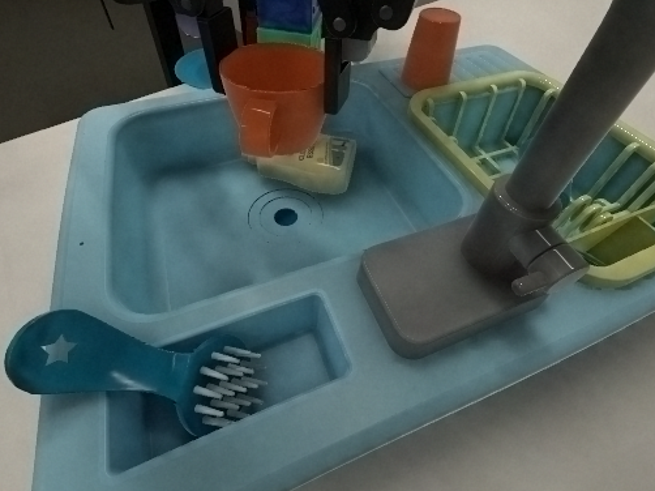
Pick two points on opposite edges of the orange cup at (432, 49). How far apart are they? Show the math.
True span ≈ 3.5 cm
Edges: (409, 44), (453, 55)
Span in the image = √((453 - 409)² + (55 - 44)²) = 45 px
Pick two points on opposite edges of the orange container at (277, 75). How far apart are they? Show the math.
True span ≈ 4.6 cm
Edges: (228, 100), (323, 98)
Span in the image = √((323 - 228)² + (100 - 98)²) = 95 px
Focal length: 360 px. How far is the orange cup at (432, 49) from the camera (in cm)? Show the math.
Distance from the camera = focal length × true span / span in the image = 360 × 3.5 / 45 = 28.0 cm
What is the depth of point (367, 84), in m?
0.303
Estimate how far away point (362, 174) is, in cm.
30.9
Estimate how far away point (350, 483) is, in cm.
19.6
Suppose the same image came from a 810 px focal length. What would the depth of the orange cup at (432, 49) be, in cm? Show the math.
Distance from the camera = focal length × true span / span in the image = 810 × 3.5 / 45 = 63.0 cm
